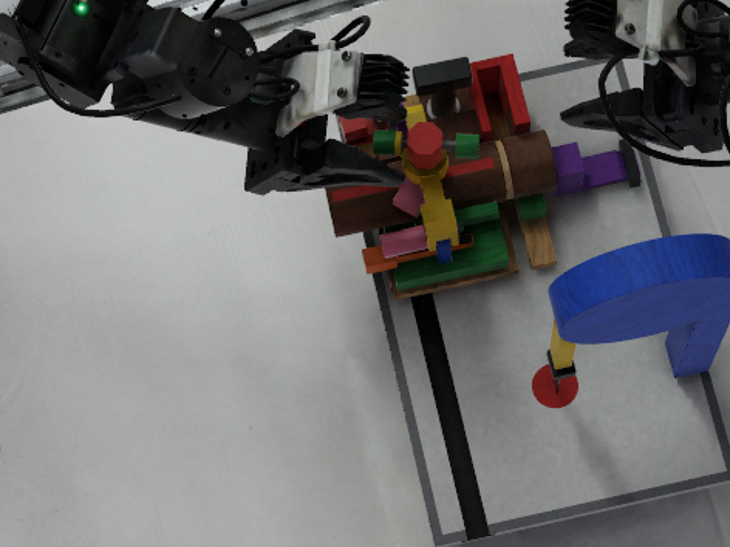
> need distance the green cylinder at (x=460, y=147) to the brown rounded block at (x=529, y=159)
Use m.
0.09 m
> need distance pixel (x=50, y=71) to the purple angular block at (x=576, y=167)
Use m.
0.41 m
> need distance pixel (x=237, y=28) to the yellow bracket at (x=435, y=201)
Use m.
0.24 m
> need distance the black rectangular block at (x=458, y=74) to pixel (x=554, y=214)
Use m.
0.14 m
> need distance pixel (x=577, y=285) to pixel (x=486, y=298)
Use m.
0.26 m
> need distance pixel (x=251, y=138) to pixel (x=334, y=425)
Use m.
0.30 m
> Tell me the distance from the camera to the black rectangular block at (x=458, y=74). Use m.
1.51 m
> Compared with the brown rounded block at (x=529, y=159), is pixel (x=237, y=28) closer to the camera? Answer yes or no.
yes
